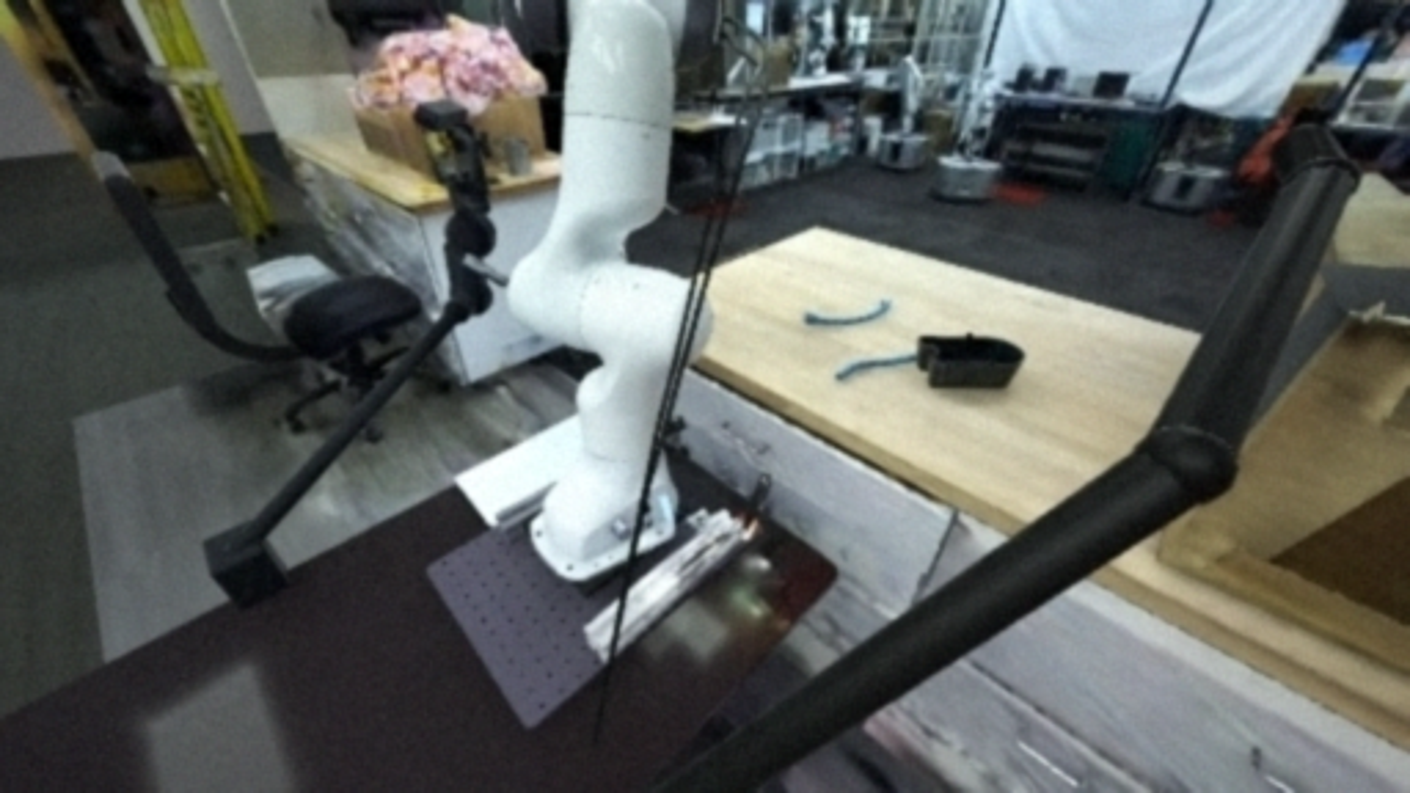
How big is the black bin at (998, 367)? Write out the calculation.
Real size ≈ 18.4 cm
Edge pixels: (917, 360), (1023, 360)
Size in pixels = 1023 - 917 = 106 px
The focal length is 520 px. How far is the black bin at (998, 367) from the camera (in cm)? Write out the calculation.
Depth = focal length * real size / size in pixels = 520 * 18.4 / 106 = 90.3 cm
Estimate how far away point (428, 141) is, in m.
0.885
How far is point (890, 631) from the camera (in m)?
0.243
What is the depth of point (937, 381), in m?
0.934
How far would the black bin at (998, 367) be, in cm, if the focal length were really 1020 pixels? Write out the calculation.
Depth = focal length * real size / size in pixels = 1020 * 18.4 / 106 = 177.1 cm
